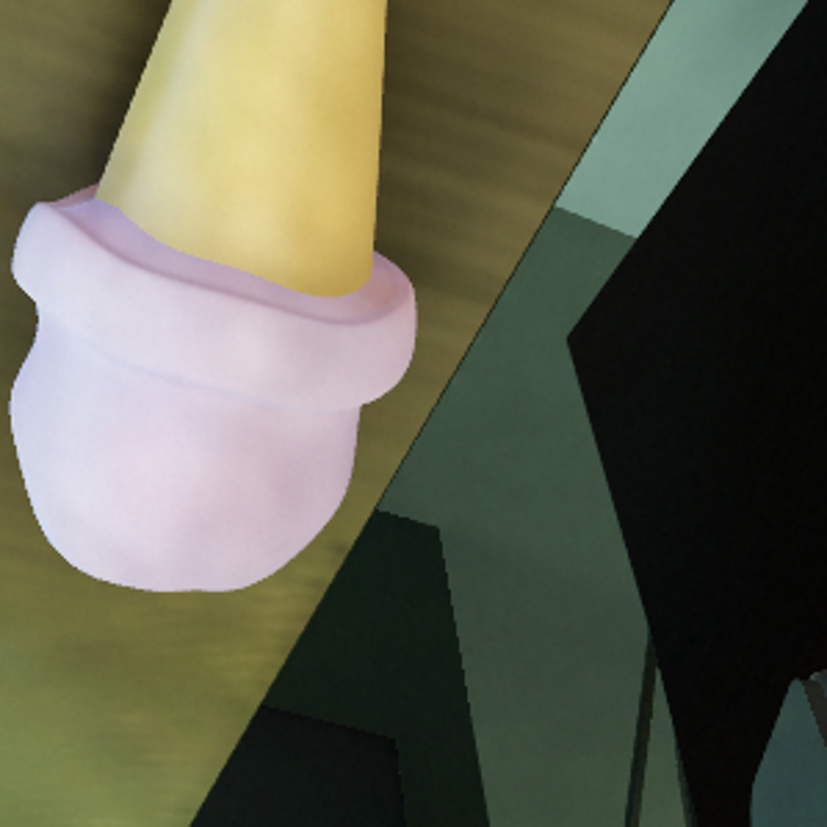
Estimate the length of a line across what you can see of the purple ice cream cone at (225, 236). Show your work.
Actual size ~ 3.3 cm
Endpoints: (19, 236), (372, 236)
Size in the image = 372 - 19 = 353 px
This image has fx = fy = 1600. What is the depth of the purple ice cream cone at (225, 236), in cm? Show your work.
Depth = focal length * actual size / size in the image = 1600 * 3.3 / 353 = 15.0 cm
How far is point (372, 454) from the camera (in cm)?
20.0
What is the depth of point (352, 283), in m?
0.152
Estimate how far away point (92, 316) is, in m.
0.144
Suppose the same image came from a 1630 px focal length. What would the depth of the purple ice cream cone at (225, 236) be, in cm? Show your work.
Depth = focal length * actual size / size in the image = 1630 * 3.3 / 353 = 15.2 cm
